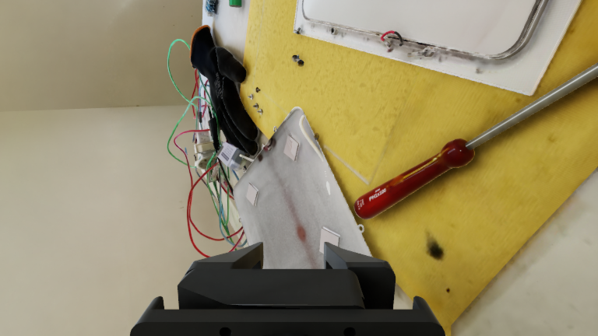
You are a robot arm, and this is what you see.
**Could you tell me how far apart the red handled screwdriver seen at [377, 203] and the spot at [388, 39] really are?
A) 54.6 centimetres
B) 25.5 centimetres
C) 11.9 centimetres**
C)

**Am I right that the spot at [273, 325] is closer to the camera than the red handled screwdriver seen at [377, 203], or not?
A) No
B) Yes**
B)

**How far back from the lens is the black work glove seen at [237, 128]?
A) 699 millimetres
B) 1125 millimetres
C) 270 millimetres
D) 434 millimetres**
D)

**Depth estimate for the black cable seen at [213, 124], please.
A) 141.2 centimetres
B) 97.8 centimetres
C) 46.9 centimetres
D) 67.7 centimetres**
C)

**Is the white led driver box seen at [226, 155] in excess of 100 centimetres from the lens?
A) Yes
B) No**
B)

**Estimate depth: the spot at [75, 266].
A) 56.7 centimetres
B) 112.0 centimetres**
A)

